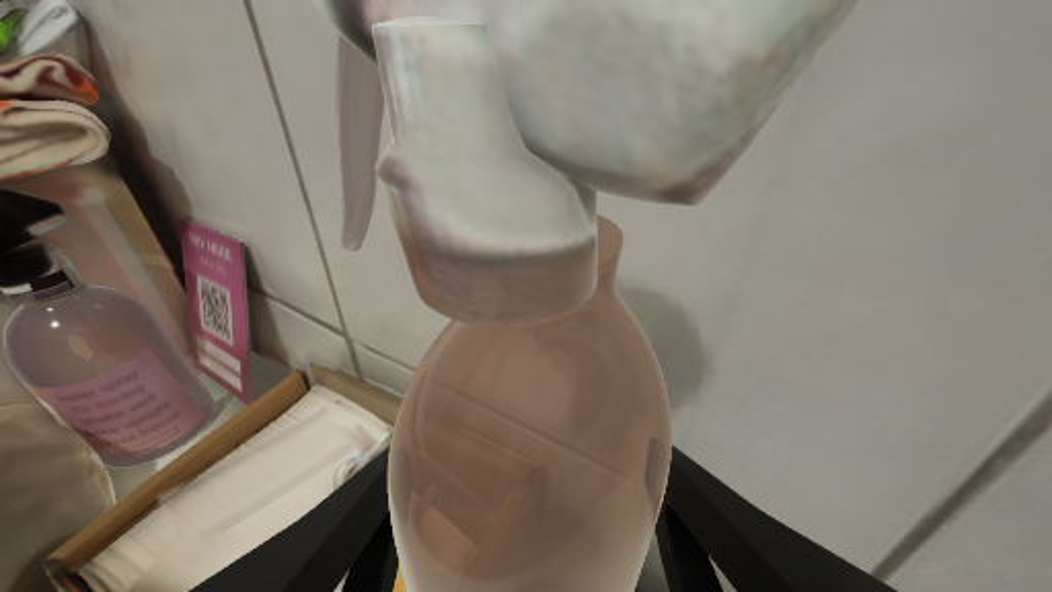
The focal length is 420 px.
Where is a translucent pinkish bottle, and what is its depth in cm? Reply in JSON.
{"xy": [136, 373], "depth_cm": 32.2}
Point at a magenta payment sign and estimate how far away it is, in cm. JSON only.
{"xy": [229, 313], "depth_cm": 37.2}
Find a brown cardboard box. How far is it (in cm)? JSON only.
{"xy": [136, 506], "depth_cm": 24.3}
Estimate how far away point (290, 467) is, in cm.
27.6
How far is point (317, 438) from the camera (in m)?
0.294
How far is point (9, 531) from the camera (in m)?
0.232
